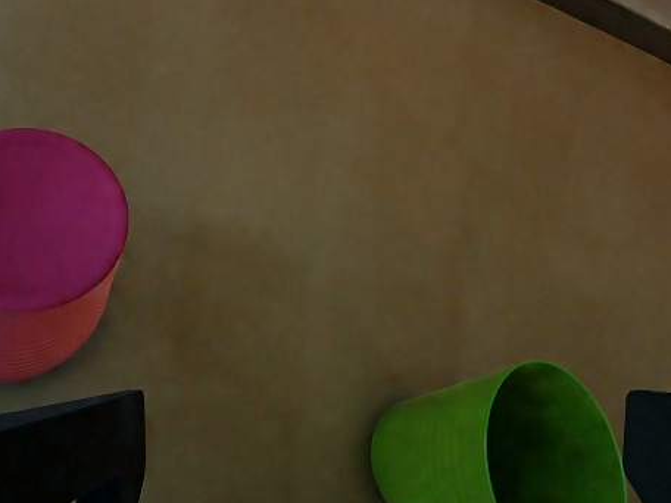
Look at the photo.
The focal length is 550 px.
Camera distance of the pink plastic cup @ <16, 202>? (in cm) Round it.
15 cm
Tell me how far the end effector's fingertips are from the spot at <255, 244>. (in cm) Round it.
19 cm
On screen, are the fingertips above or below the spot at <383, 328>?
below
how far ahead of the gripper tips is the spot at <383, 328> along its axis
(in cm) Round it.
20 cm
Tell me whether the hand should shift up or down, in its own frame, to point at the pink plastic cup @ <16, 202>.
up
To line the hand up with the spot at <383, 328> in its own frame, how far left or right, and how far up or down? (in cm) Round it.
right by 4 cm, down by 5 cm
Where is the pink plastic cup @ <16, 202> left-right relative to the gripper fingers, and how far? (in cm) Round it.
left by 9 cm
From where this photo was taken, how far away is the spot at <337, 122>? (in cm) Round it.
33 cm
